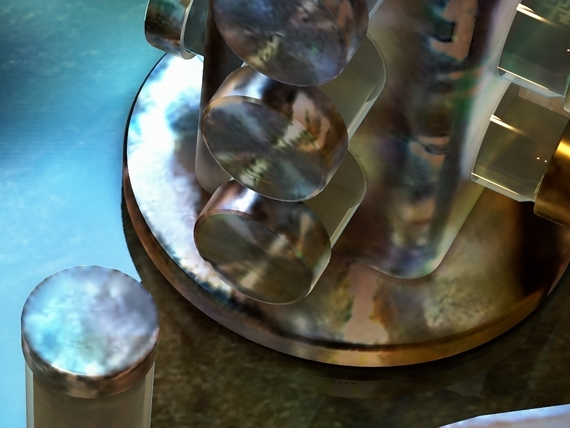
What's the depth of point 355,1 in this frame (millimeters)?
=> approx. 621mm
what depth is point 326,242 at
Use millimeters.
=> approx. 715mm
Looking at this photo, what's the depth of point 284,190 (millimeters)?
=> approx. 683mm
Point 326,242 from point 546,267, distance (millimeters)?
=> approx. 110mm
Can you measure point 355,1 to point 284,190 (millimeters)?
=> approx. 85mm
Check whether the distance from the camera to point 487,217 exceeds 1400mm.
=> no
